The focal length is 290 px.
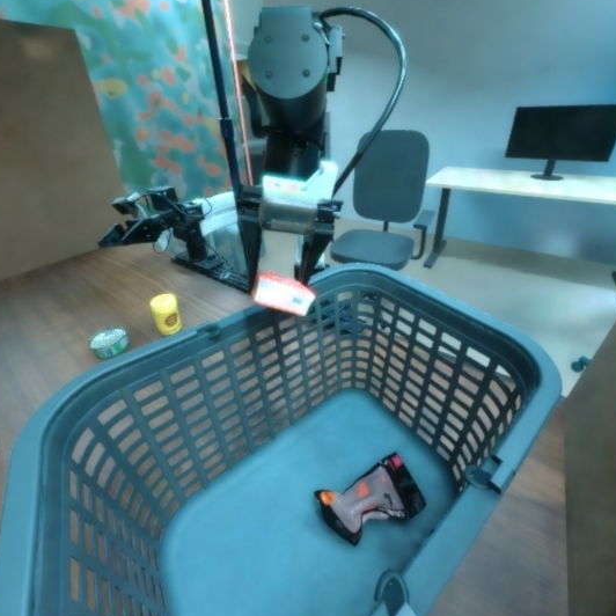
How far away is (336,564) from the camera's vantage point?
408 mm

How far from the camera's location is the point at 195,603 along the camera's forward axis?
393mm

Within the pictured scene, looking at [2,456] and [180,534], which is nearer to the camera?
[180,534]

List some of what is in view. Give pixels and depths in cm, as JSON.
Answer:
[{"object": "yellow container", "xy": [168, 317], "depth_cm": 75.4}, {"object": "blue grey plastic basket", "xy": [249, 572], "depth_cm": 40.9}]

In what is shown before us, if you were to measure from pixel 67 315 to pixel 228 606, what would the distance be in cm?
84.2

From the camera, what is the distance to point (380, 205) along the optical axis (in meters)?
1.81

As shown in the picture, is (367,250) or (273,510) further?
(367,250)

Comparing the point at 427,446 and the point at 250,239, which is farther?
the point at 427,446

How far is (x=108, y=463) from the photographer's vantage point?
54.7 centimetres

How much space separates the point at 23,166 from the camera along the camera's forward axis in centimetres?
96.4

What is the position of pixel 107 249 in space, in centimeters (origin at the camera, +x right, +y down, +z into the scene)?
(-85.3, -28.6, 125.3)

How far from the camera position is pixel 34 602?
0.20 m

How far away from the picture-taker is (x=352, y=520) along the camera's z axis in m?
0.41

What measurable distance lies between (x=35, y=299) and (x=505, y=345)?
1.25 m

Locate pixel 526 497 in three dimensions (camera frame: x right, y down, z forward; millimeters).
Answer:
(316, 255, 466)

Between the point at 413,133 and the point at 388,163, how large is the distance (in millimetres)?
217

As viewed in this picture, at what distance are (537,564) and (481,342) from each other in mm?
289

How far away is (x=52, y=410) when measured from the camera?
28.2 cm
